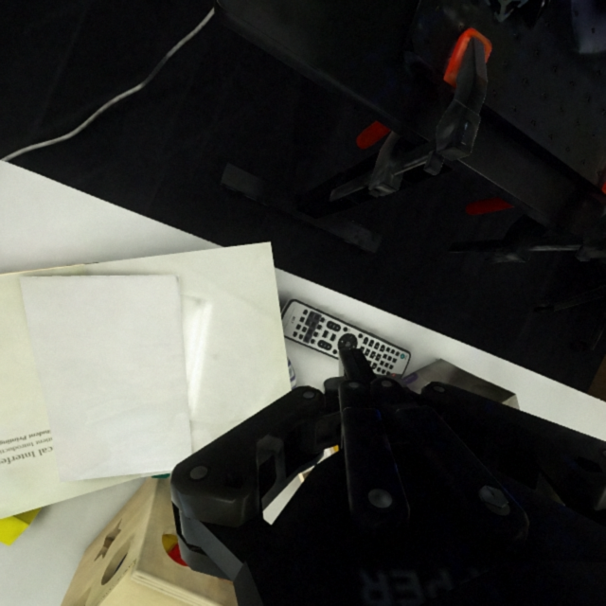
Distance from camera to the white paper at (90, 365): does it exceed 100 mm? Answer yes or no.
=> yes
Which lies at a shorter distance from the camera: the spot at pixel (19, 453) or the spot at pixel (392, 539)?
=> the spot at pixel (392, 539)
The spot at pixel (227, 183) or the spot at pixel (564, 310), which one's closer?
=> That would be the spot at pixel (227, 183).
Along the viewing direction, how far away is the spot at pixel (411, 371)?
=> Somewhere near 480 mm.
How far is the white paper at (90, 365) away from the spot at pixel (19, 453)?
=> Roughly 113 mm in a straight line.
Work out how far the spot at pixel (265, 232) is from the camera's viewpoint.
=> The depth is 1121 mm.
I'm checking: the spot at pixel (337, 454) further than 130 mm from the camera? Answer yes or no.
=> no
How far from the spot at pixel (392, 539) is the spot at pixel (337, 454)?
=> Straight line: 30 mm.
